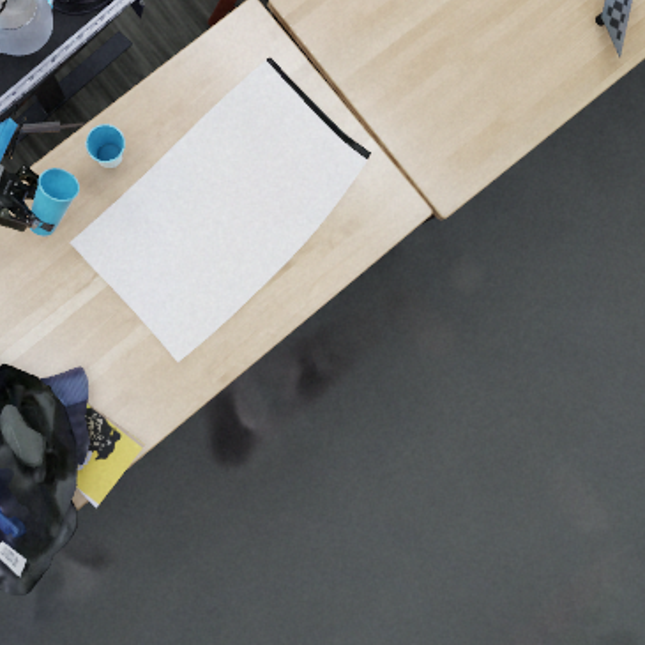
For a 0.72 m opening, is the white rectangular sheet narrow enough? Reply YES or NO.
YES
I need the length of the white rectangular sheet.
Approx. 0.57 m
